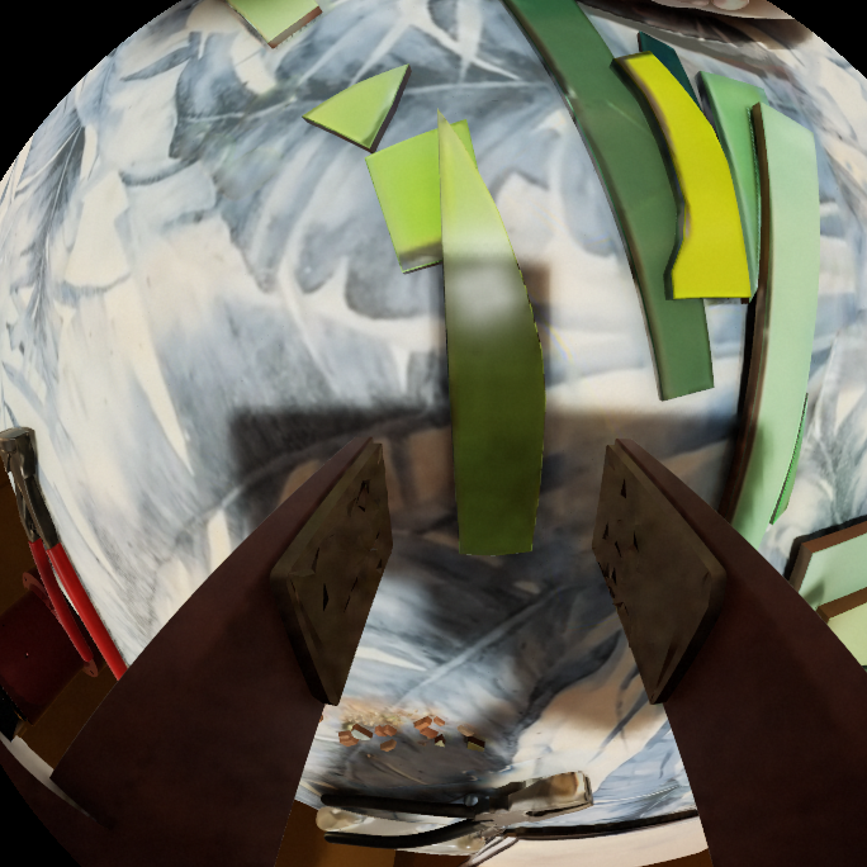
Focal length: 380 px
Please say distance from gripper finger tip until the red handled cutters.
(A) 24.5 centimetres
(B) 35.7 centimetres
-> A
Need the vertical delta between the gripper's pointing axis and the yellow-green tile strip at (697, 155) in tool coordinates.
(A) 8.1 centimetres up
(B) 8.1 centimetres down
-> A
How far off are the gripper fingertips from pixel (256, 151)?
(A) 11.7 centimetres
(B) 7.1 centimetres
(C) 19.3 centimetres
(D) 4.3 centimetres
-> A
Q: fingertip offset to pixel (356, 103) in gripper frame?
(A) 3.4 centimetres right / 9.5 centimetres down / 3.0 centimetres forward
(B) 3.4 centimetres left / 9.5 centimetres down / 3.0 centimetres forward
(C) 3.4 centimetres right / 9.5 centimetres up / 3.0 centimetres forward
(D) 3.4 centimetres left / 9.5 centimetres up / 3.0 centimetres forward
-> D
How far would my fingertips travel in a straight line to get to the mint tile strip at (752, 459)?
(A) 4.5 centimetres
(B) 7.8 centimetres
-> B
